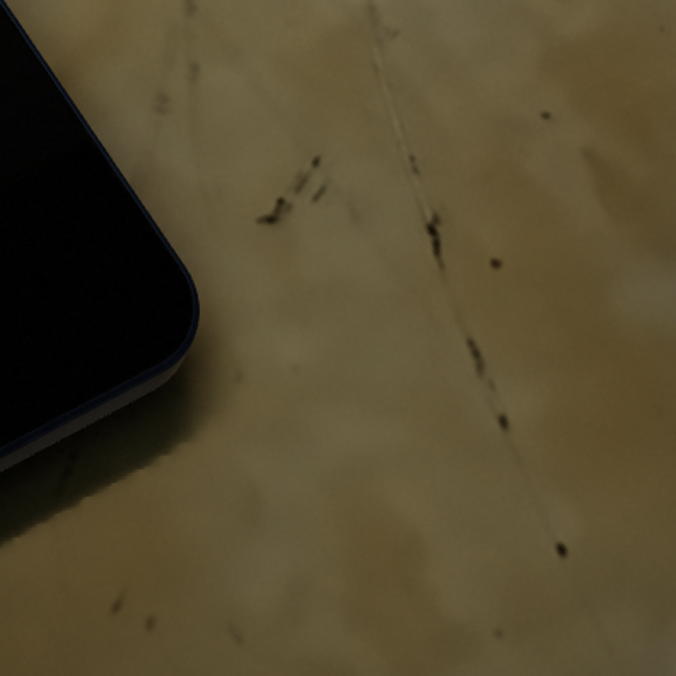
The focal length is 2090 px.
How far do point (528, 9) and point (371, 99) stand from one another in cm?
3.6

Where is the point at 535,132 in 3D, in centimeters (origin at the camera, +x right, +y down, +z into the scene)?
(3.2, -3.3, 33.9)

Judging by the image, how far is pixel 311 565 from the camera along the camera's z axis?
298 mm

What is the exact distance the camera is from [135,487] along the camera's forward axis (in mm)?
295

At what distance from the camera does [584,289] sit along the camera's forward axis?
0.33 m

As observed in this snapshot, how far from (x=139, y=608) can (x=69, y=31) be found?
0.09 meters

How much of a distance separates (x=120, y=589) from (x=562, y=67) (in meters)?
0.12

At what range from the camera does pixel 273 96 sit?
12.90 inches

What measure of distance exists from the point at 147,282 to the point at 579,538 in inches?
2.97

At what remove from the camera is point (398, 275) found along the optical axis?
0.32m

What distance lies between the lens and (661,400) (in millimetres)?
326

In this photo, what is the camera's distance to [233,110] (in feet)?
1.06

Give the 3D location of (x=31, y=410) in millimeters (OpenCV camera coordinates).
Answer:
(-41, 10, 281)

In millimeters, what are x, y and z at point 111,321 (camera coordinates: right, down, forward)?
(-31, -2, 289)

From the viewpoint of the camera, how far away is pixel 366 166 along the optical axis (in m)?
0.33

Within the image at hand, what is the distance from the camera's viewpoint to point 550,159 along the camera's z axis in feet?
1.11

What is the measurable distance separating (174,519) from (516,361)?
61 mm

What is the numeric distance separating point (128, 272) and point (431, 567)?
2.40 inches

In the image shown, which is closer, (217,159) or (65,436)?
(65,436)
